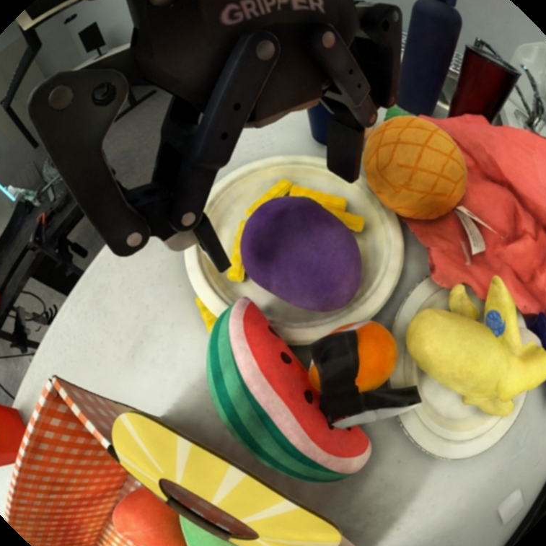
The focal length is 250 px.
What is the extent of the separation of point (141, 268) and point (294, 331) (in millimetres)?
153

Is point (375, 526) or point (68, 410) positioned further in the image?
point (375, 526)

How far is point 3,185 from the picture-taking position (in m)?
0.502

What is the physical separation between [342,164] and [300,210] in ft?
0.124

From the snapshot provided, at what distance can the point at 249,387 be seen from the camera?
0.107 metres

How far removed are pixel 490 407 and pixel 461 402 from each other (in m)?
0.026

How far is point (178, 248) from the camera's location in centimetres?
9.1

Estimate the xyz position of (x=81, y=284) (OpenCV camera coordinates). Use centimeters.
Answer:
(-20.3, 1.2, 21.1)

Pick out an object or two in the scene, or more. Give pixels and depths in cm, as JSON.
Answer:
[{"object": "dark blue bottle", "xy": [424, 47], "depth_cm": 19.0}, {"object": "toy watermelon slice", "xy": [311, 449], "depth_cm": 9.9}, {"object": "orange pineapple plushie", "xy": [403, 173], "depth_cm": 14.5}, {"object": "orange fruit plushie", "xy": [373, 348], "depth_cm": 11.7}, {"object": "yellow banana plushie", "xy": [489, 365], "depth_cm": 10.6}, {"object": "tumbler", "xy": [488, 94], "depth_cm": 18.0}]

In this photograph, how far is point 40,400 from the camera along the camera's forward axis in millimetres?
70

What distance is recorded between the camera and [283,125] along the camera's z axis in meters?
0.284

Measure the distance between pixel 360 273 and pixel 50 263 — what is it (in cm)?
65.0

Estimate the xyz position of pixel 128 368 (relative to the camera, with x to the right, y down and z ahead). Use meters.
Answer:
(-0.120, 0.080, 0.174)

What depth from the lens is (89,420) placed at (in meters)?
0.069

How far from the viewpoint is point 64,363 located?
176 mm

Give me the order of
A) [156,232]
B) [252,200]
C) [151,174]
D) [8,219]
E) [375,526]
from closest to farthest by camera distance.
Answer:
[156,232] < [375,526] < [252,200] < [8,219] < [151,174]

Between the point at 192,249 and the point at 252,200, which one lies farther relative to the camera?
the point at 252,200

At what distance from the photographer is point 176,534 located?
0.268 feet
